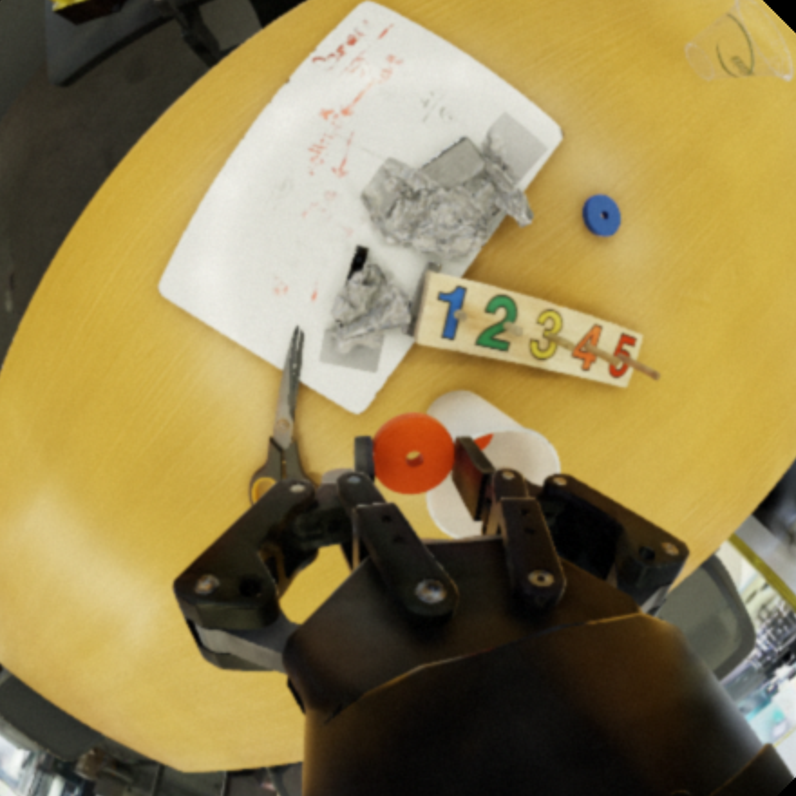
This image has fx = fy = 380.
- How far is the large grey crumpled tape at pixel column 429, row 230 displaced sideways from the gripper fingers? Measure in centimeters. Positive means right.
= +3.1
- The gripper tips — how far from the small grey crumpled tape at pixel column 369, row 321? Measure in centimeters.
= 13.1
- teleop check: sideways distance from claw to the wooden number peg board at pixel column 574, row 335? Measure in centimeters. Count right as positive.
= +15.6
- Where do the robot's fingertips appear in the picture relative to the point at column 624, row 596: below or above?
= above
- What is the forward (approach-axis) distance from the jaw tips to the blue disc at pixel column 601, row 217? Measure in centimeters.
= 12.5
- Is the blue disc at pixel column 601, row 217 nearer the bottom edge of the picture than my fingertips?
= no
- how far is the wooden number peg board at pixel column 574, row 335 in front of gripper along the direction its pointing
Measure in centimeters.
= 12.1
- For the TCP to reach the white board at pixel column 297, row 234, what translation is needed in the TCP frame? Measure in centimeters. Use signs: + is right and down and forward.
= -6.4, -11.3, +13.4
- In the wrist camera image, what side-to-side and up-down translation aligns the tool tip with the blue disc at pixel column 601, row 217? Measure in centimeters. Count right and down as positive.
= +18.2, -14.3
